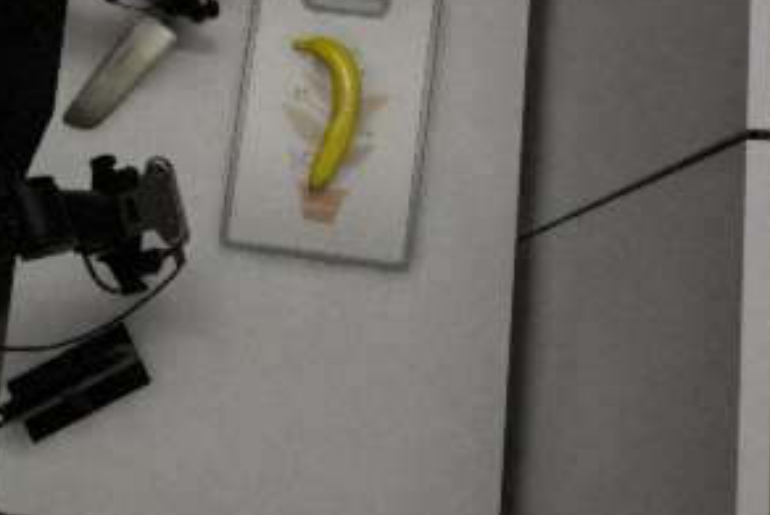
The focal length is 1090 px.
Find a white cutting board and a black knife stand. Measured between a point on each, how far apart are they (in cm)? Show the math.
White cutting board: at (346, 215), depth ~ 129.5 cm
Black knife stand: at (72, 381), depth ~ 122.9 cm
Gap in the image plane ~ 36.5 cm
Depth gap = 129.5 - 122.9 = 6.6 cm
Total distance = sqrt(gap in the image plane**2 + depth gap**2) = sqrt(36.5**2 + 6.6**2) = 37.1 cm
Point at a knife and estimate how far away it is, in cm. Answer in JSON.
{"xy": [127, 59], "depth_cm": 134.8}
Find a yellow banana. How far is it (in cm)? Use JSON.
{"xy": [328, 48], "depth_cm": 128.9}
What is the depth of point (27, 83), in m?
1.94
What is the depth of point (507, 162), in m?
1.30
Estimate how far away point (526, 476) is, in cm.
122.7
